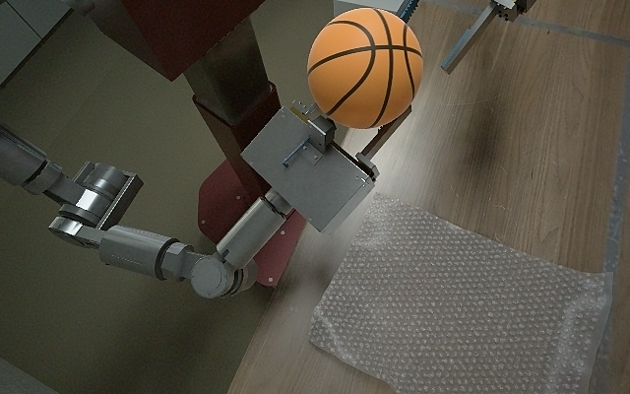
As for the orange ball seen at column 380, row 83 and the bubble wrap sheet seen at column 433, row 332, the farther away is the bubble wrap sheet.
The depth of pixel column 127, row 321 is 147.3 cm.
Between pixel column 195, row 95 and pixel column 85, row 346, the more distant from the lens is pixel column 85, row 346.
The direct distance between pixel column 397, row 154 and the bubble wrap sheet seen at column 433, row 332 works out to 31.5 cm.
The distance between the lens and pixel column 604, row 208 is 62.8 cm.
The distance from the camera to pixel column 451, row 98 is 74.3 cm.
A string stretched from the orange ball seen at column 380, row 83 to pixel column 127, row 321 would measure 149.7 cm.
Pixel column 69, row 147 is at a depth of 184.3 cm.
